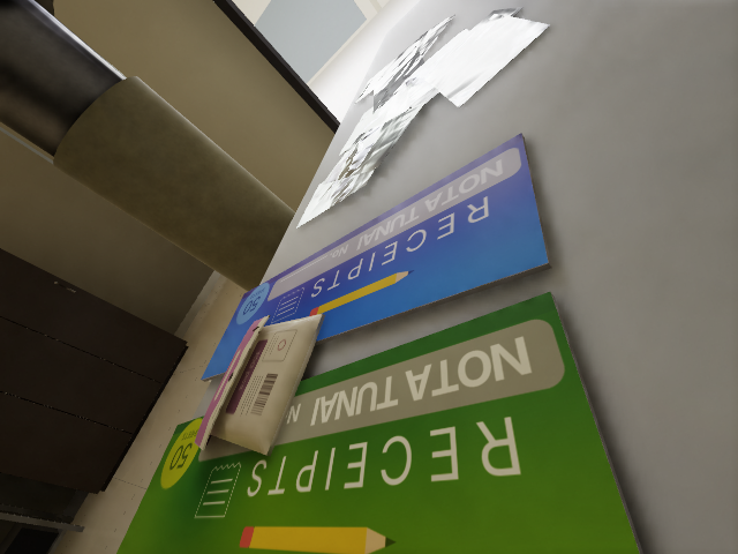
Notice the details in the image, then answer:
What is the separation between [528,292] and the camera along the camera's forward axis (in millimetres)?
124

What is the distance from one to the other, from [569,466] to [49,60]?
0.56 metres

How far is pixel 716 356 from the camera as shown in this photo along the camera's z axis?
79 millimetres

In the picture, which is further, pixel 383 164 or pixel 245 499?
pixel 383 164

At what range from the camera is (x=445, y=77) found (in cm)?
30.4

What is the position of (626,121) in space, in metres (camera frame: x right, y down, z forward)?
(0.106, -0.064, 0.139)

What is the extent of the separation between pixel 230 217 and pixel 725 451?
494mm

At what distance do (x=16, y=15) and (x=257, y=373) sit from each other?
46.8 cm

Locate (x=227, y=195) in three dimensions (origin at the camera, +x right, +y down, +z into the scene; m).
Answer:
(-0.195, -0.112, 0.465)

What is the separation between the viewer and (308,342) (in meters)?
0.20

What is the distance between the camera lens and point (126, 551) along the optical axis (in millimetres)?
205

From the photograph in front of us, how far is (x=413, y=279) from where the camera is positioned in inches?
6.60

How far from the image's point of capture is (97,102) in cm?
37.9

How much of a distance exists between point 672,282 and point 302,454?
0.15m

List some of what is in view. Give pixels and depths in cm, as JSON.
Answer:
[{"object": "foil bag", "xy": [460, 76], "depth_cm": 28.5}, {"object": "foil sachet", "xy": [314, 209], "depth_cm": 35.9}]

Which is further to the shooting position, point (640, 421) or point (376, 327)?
point (376, 327)

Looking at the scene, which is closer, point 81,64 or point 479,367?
point 479,367

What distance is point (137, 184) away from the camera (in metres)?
0.42
